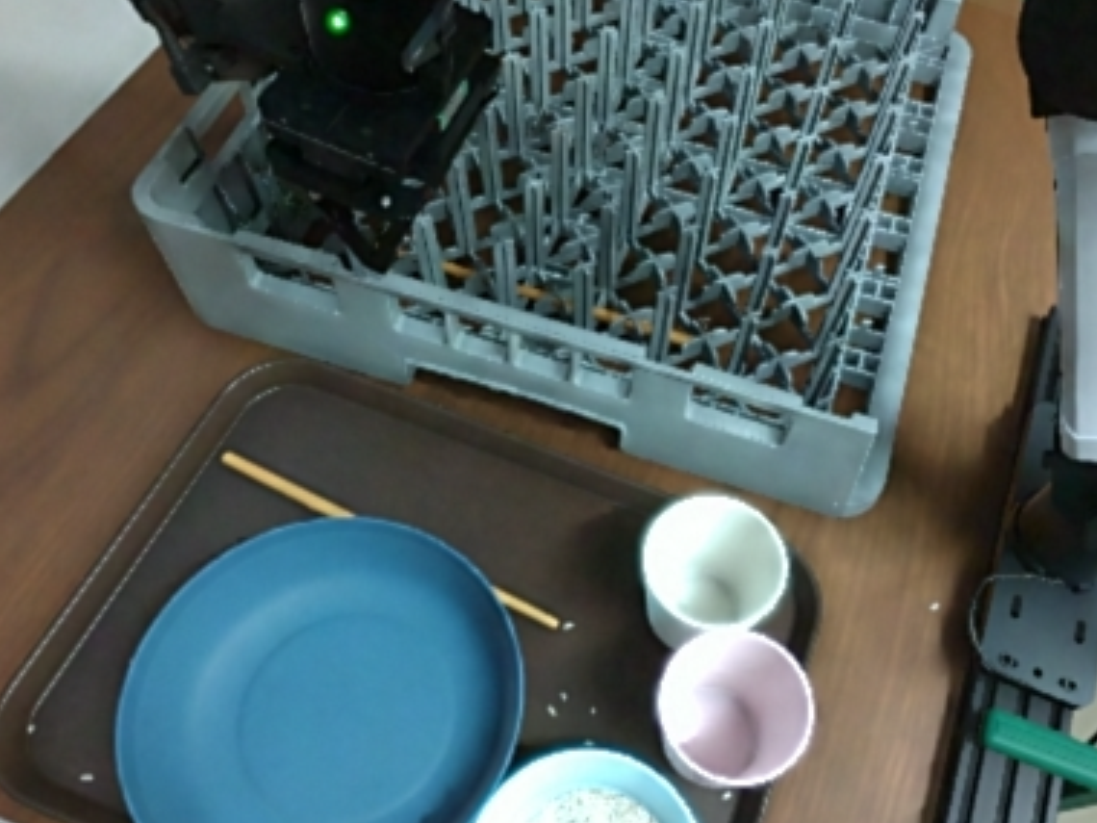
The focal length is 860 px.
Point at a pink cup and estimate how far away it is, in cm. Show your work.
Pixel: (746, 729)
Edges: (658, 707), (811, 707)
Apparent size = 811 − 658 = 153 px
Real size ≈ 8.1 cm
Distance = focal length × real size ÷ apparent size = 860 × 8.1 ÷ 153 = 45.5 cm
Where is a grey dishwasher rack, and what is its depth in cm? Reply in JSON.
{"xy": [359, 330], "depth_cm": 54.1}
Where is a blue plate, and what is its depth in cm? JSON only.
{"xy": [388, 743], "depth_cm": 47.7}
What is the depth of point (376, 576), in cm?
51.1
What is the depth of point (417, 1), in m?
0.328
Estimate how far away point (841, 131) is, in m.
0.724
